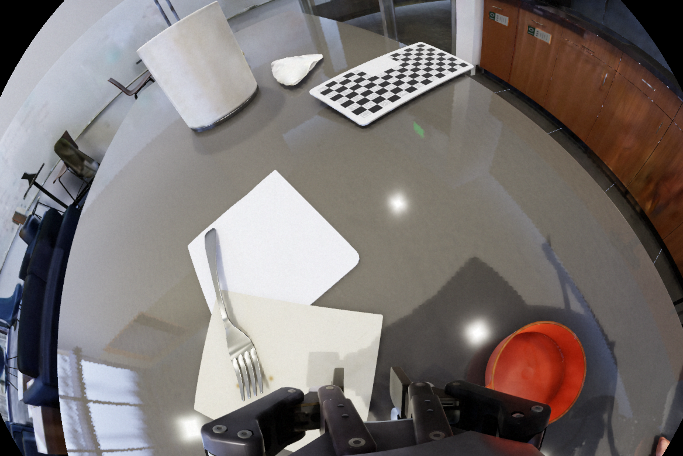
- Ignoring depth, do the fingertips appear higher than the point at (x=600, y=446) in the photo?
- Yes.
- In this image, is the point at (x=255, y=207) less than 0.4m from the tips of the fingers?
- yes
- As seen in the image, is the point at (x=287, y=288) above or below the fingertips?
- In the image, the point at (x=287, y=288) is above the fingertips.
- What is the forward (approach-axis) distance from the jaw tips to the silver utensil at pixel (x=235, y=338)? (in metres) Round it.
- 0.05m along the approach axis.
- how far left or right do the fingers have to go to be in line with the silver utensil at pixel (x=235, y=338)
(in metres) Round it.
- Approximately 0.11m to the left.
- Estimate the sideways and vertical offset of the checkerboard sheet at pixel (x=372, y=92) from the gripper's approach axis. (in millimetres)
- Go 26mm to the right and 339mm up.
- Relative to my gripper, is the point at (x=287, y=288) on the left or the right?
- I'm going with left.
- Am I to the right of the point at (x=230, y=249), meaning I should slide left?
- yes
